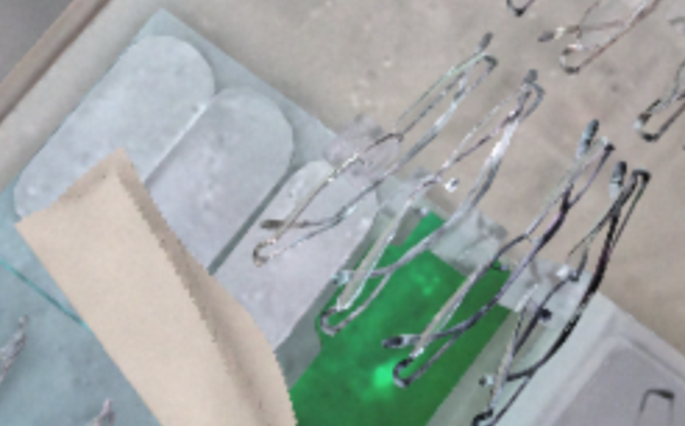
Tell me the distance between the camera and the surface at <218, 307>. Answer: 0.571 m
What distance separates the beige cleaning cloth at <90, 263> from the camera? Answer: 0.567 m
How far do you reckon the surface at <146, 324> is from the beige cleaning cloth at <90, 263>? Answer: 0.035 m
Check whether the distance from the camera to the black frame eyeglasses at <547, 293> exceeds 0.23 m. Answer: yep
Estimate how far from the lens the surface at <71, 238> is. Answer: 0.569 m
